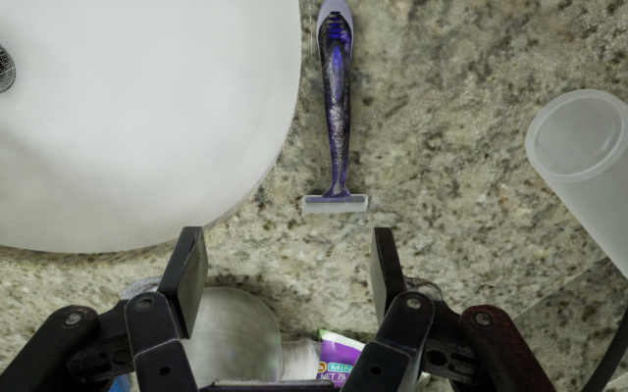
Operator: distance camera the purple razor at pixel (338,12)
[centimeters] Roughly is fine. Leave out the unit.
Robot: 24
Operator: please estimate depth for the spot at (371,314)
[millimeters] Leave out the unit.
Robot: 364
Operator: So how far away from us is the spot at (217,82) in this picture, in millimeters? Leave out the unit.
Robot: 379
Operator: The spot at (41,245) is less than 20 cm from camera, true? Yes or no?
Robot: No.
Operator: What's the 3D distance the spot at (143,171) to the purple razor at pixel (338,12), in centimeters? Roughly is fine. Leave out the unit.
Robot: 25
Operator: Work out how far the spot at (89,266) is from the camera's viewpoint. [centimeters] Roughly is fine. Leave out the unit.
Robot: 33
